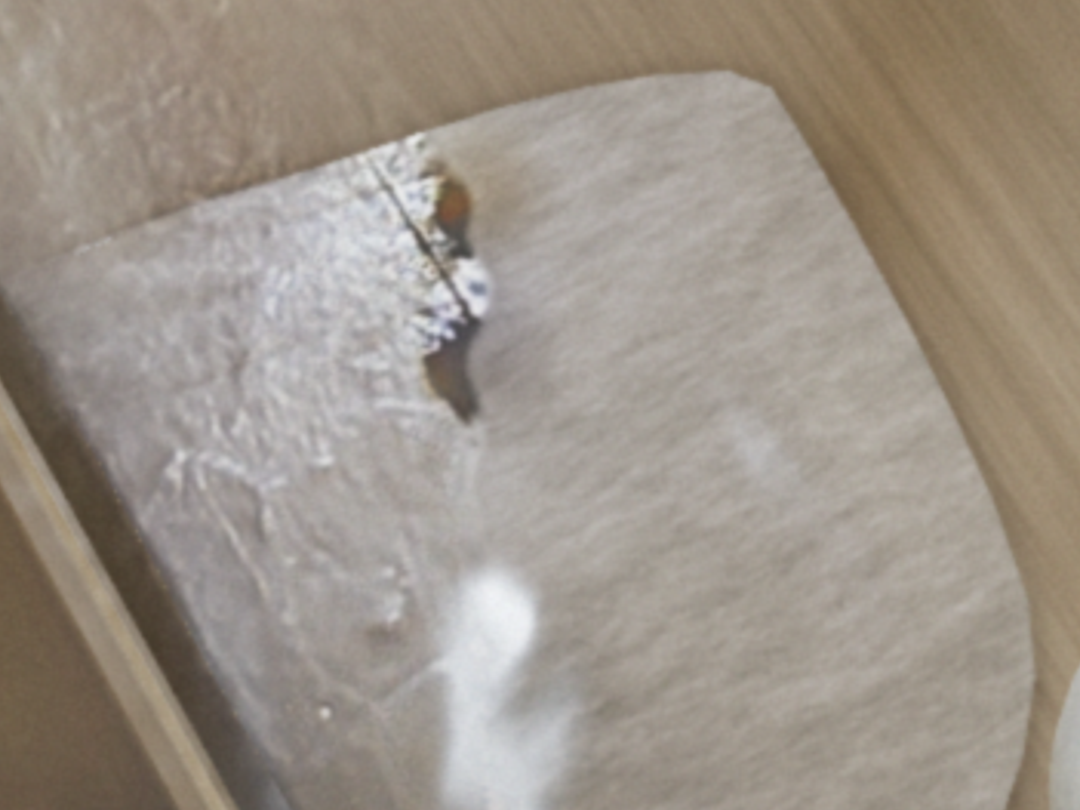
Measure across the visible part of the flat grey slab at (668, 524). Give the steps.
Physical size ≈ 28.7 cm
Opposite edges: (258, 753), (935, 376)
Size in the image = √((935 − 258)² + (753 − 376)²) = 775 px
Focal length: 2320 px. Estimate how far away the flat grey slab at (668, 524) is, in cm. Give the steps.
Distance from the camera = focal length × physical size / size in the image = 2320 × 28.7 / 775 = 85.9 cm
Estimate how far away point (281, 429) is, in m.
0.86
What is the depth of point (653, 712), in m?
0.83
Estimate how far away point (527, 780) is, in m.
0.82
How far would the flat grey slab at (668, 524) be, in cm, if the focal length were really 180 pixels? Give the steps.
Distance from the camera = focal length × physical size / size in the image = 180 × 28.7 / 775 = 6.7 cm
